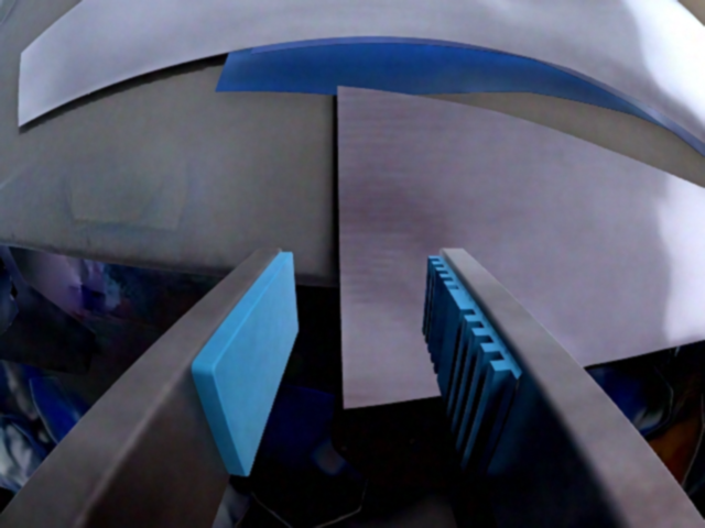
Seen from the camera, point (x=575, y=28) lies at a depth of 10.0 cm.
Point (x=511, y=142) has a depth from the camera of 11.0 cm.
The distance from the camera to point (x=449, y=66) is 10.7 cm.
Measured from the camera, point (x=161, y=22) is 10.3 cm away.
